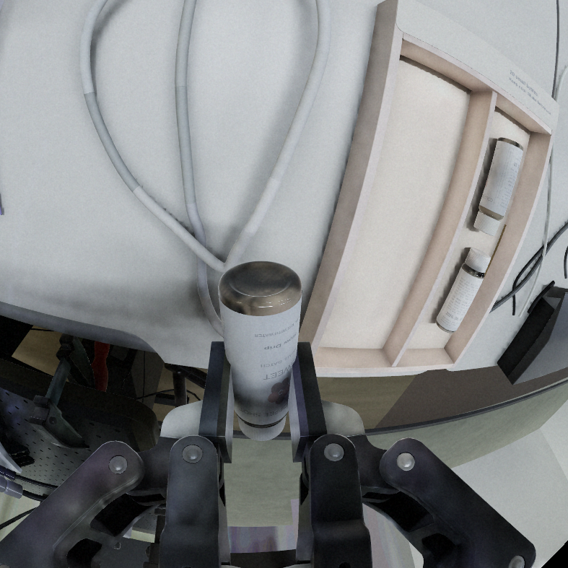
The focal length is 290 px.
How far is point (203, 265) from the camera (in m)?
0.204
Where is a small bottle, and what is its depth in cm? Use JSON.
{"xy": [248, 287], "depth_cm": 7.9}
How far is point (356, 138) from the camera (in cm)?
16.3
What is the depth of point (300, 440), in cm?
6.7
